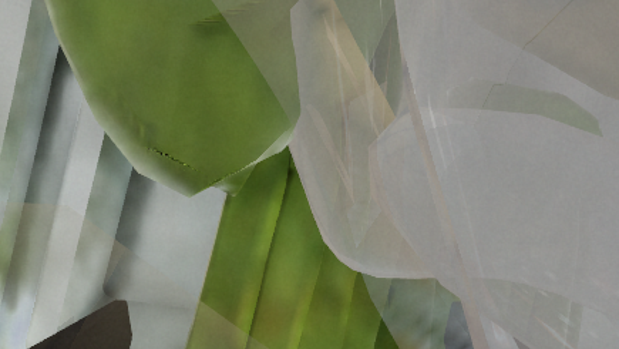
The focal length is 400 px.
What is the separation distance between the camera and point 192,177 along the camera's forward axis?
0.069 meters

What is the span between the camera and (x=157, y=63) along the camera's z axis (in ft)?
0.197

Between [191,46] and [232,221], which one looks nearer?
[191,46]

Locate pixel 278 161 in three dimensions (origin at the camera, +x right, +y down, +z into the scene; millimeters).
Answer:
(-8, -3, 100)

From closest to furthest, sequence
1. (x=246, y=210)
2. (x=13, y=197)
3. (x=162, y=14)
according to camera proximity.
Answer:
(x=162, y=14), (x=246, y=210), (x=13, y=197)

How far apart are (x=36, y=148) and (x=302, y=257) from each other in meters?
0.093

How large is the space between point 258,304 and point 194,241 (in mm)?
68

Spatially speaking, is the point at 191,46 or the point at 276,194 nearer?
the point at 191,46

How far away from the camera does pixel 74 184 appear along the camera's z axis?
0.122 metres

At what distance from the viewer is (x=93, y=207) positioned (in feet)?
0.416

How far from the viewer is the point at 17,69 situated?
10.8 centimetres

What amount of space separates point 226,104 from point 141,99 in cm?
1.3

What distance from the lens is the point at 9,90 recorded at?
0.357 feet

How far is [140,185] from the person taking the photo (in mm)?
150

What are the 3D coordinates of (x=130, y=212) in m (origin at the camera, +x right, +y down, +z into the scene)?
(-0.069, 0.015, 0.151)

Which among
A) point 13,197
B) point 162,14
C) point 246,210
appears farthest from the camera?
point 13,197

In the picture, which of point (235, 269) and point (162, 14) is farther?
point (235, 269)

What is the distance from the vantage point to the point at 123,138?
76mm

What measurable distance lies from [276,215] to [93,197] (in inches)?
2.54

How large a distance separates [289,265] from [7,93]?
0.092 meters

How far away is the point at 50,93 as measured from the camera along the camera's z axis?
123mm

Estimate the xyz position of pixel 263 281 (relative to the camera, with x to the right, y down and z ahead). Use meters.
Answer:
(-0.012, 0.027, 0.103)
